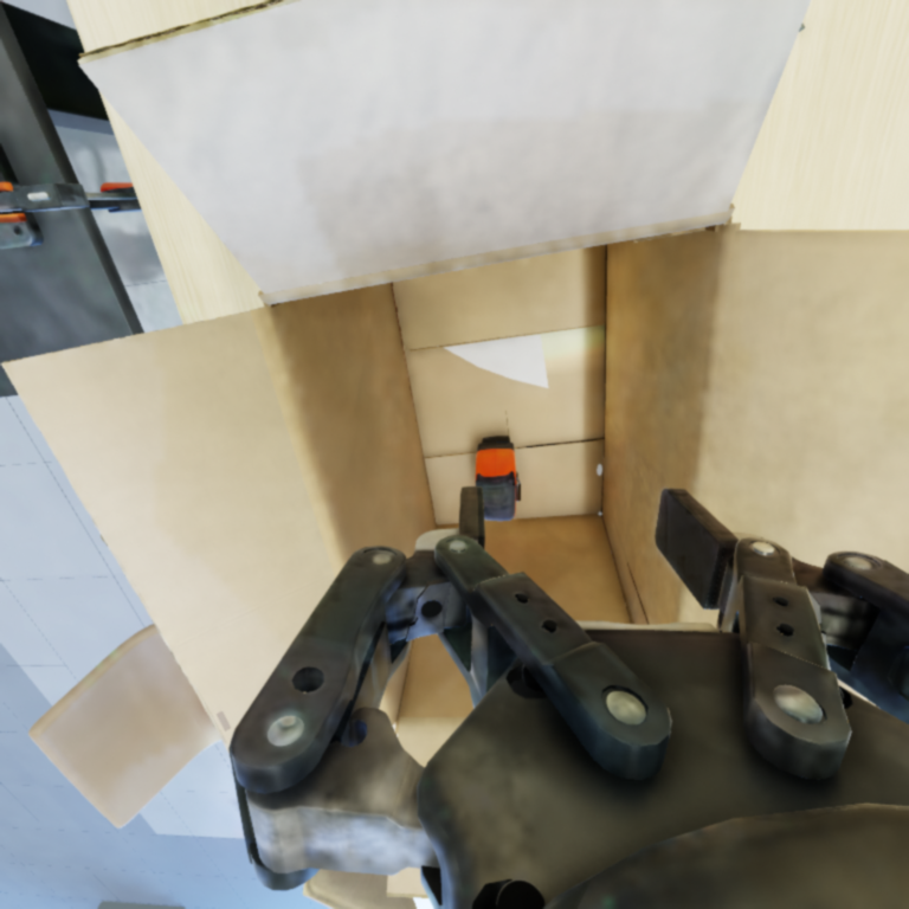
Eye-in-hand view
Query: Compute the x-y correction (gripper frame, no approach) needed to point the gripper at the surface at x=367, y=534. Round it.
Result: Approximately 0.10 m left and 0.10 m down.
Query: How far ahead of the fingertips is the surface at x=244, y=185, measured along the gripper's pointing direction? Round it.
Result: Around 0.03 m to go.
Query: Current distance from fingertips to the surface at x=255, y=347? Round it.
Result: Estimated at 0.16 m.
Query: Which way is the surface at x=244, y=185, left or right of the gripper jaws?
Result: Pretty sure it's left.
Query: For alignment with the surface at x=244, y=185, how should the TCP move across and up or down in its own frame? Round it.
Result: Shift 0.11 m left and 0.11 m up.
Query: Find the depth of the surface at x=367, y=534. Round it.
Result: I'd say 0.35 m.
